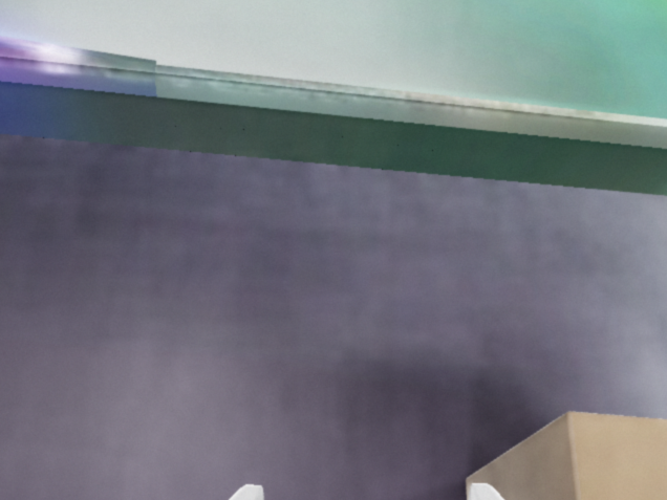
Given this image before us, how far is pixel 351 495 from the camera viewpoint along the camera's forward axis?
0.85 meters

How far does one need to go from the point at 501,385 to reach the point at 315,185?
0.38 m

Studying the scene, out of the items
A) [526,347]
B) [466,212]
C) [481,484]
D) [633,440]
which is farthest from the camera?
[466,212]

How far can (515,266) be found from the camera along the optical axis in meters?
1.03

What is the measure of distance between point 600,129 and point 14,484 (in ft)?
2.64

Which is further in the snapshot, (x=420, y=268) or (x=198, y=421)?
(x=420, y=268)

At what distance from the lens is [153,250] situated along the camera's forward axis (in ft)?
3.17

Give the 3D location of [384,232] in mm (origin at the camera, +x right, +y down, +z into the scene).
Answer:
(71, -25, 1026)

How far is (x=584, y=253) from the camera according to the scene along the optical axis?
1.05 m

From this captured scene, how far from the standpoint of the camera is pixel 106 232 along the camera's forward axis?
0.97m

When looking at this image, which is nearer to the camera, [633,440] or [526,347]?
[633,440]

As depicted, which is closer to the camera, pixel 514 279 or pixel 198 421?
pixel 198 421

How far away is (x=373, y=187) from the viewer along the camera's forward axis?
1059 mm

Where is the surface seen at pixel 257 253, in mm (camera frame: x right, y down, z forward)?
(-102, 4, 985)

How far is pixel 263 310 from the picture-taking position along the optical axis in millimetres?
947

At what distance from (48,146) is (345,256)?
0.44m

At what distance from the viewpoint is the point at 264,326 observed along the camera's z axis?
938 mm

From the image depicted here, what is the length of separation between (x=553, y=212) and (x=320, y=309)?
1.271 feet

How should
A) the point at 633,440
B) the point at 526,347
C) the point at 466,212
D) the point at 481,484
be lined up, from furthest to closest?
the point at 466,212 > the point at 526,347 > the point at 633,440 > the point at 481,484

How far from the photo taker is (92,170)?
1.01 m

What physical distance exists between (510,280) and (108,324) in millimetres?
536

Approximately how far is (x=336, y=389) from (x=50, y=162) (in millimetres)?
495

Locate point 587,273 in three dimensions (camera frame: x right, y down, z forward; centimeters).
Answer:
(36.2, 3.3, 104.0)
